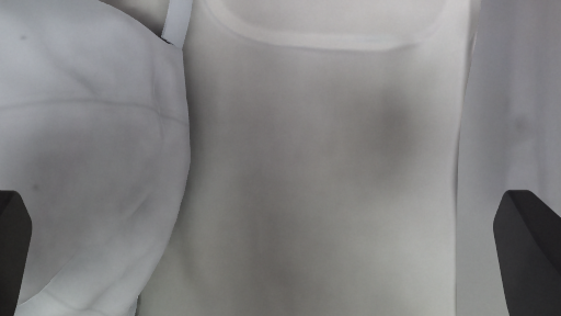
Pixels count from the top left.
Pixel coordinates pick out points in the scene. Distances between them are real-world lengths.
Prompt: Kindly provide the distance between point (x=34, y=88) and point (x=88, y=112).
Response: That's roughly 2.1 cm.

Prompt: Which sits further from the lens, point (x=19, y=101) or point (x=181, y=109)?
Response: Farther: point (x=181, y=109)

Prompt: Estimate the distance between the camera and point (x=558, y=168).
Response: About 83.6 cm.

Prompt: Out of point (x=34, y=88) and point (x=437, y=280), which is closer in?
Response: Point (x=34, y=88), by the look of it.

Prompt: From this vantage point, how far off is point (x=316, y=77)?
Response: It's about 33.3 cm away.

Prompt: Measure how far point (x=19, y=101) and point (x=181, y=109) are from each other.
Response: The distance is about 10.5 cm.

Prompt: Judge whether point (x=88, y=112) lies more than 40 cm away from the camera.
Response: No.

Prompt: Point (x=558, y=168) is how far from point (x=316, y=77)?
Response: It's about 63.3 cm.

